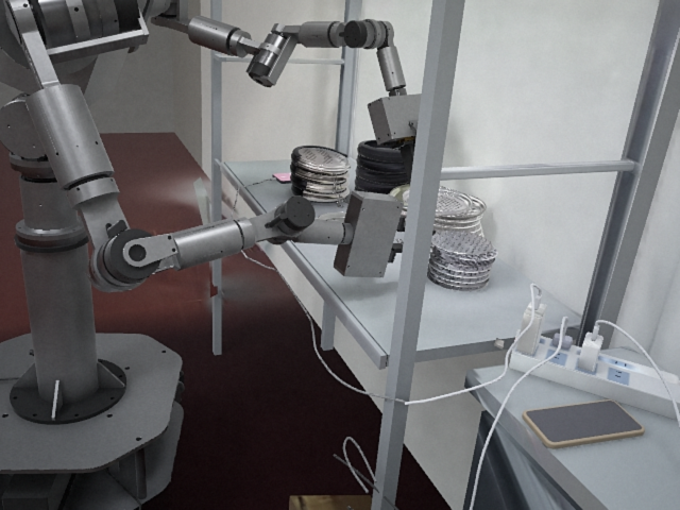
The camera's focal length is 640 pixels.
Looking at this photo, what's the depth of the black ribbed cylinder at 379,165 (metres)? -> 1.6 m
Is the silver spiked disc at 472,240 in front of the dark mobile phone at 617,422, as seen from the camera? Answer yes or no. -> no
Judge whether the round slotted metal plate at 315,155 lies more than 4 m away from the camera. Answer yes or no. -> no
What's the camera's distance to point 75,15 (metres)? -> 0.8 m
